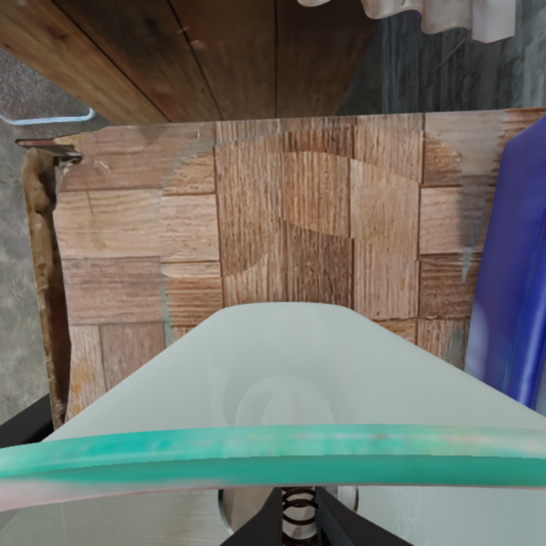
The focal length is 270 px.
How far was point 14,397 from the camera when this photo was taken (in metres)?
1.23

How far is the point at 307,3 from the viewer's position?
256mm

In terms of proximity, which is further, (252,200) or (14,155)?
(14,155)

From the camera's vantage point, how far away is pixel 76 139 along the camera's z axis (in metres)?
0.20

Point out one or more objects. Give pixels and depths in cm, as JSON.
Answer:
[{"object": "dark metal coil spring", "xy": [300, 502], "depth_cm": 10.9}]

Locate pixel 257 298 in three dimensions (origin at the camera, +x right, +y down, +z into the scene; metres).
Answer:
(-0.012, 0.019, 0.209)

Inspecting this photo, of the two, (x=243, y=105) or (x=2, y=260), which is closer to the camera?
(x=243, y=105)

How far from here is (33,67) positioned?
1.952 feet

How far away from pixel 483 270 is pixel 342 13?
0.56m

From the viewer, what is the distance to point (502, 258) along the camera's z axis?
0.18 m

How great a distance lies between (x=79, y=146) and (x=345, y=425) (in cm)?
24.6

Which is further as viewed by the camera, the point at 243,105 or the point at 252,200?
the point at 243,105

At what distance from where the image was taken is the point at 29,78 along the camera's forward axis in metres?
1.07

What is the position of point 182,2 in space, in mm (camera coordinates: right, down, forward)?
(-152, -454, 455)

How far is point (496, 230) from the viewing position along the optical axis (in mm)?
187

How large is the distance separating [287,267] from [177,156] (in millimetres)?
114

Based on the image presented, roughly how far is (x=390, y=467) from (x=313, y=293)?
174 mm

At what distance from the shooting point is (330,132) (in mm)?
195
